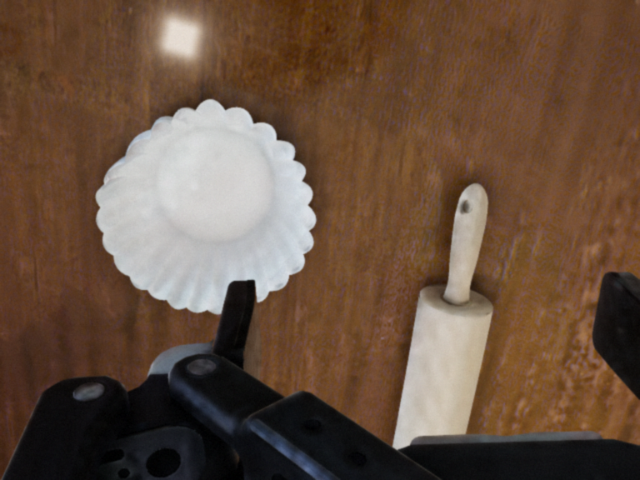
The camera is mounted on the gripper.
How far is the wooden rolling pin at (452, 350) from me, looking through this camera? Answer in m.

0.466

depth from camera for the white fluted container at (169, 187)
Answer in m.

0.470

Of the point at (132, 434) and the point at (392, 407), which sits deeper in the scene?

point at (392, 407)

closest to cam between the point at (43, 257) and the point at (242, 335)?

point at (242, 335)

